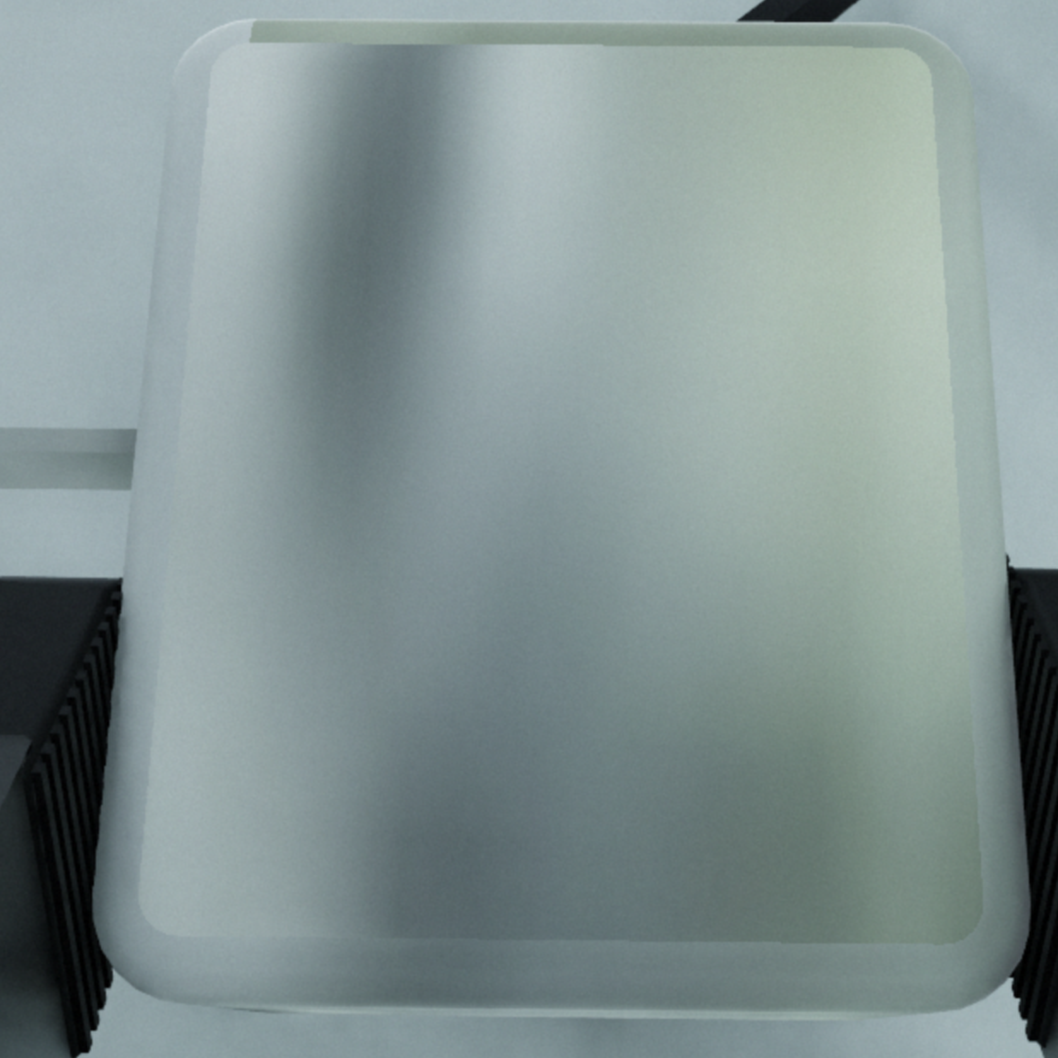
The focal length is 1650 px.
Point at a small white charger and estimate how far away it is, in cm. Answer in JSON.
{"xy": [539, 436], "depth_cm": 8.5}
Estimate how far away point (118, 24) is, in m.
0.200
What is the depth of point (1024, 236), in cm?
19.0
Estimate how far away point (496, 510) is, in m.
0.083
